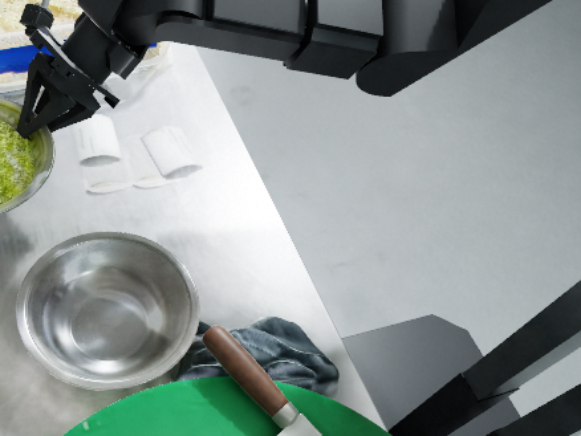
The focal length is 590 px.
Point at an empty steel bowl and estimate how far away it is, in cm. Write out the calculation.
Position in the image: (76, 334)
Opposite edges: (16, 310), (199, 310)
Span in the image = 199 - 16 = 183 px
Physical span: about 18.9 cm
Distance from the camera = focal length * physical span / span in the image = 590 * 18.9 / 183 = 60.9 cm
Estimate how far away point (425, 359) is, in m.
1.312
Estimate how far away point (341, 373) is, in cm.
66.3
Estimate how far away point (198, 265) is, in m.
0.717
